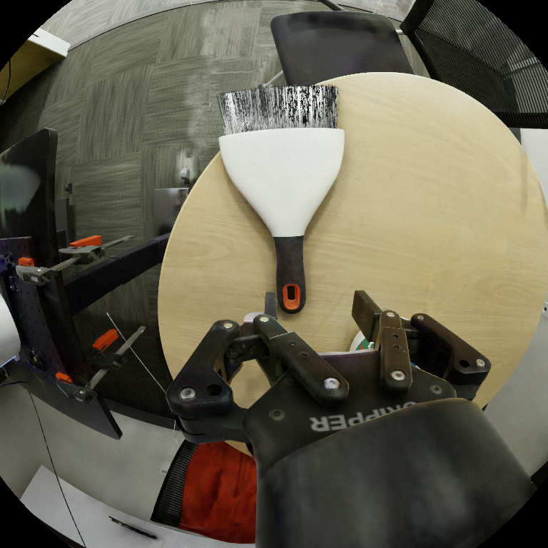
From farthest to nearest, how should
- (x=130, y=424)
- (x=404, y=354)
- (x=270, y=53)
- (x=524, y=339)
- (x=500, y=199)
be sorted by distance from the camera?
(x=130, y=424), (x=270, y=53), (x=524, y=339), (x=500, y=199), (x=404, y=354)

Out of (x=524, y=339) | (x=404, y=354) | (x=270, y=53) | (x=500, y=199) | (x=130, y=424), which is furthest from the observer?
(x=130, y=424)

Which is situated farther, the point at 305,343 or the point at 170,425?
the point at 170,425

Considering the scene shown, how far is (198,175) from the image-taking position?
3.063 feet

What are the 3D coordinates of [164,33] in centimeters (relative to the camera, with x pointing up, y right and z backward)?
(126.4, -57.7, -66.5)

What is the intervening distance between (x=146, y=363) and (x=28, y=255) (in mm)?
1310

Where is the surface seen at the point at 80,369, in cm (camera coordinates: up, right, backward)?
(-16.3, -32.8, -27.8)

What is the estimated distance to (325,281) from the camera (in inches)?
12.06

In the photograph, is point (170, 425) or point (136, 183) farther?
point (170, 425)

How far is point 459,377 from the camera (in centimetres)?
7.2

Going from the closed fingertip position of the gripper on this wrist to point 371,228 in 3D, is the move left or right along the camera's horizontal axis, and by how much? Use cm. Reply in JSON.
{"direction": "right", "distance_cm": 9.6}

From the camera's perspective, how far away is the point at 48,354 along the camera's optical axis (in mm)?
261

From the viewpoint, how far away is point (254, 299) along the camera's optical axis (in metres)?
0.316

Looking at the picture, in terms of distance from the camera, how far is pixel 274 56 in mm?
745

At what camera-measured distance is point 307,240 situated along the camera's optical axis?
290 mm

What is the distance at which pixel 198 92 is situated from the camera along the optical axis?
2.641ft

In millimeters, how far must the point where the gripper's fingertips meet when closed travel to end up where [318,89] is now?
244

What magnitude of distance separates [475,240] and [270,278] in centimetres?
33.9

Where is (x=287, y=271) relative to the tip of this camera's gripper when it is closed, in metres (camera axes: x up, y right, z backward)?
(0.023, -0.014, -0.099)

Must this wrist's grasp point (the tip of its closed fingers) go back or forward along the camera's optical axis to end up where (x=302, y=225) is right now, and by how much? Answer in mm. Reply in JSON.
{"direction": "forward", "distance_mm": 81}

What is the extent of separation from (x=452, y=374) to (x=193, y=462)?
59.3cm

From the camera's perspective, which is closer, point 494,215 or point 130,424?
point 494,215

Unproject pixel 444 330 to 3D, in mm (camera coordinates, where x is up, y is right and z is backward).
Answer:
(-30, 91, -100)

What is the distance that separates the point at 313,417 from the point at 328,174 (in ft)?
0.769

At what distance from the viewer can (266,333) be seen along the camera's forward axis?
0.351ft

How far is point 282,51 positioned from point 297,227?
543mm

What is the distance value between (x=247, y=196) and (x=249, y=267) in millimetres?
95
